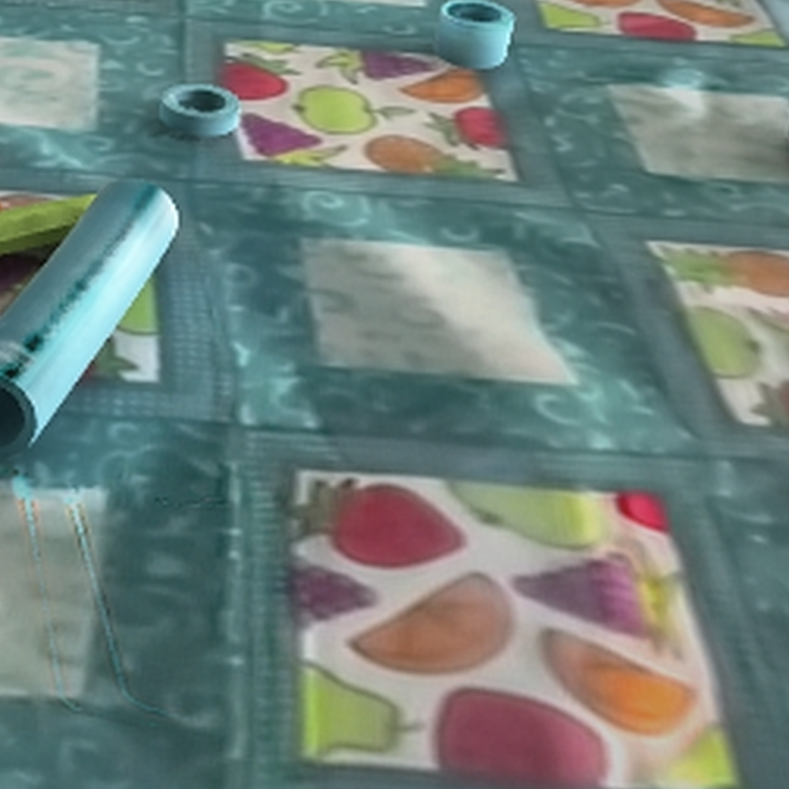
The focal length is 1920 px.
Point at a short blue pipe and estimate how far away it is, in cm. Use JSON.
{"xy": [98, 261], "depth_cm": 41.6}
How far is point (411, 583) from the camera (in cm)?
36.1
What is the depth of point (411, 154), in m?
0.522
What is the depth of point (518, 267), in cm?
47.1
